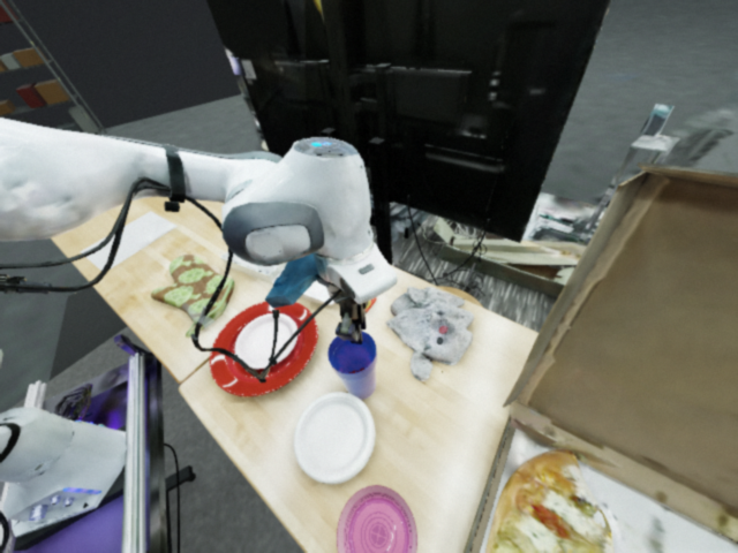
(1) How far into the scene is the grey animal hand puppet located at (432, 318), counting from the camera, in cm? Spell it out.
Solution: sixty-eight centimetres
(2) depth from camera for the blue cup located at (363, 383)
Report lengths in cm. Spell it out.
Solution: fifty-four centimetres
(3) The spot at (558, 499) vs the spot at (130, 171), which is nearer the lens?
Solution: the spot at (130, 171)
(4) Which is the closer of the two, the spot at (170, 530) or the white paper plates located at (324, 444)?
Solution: the white paper plates located at (324, 444)
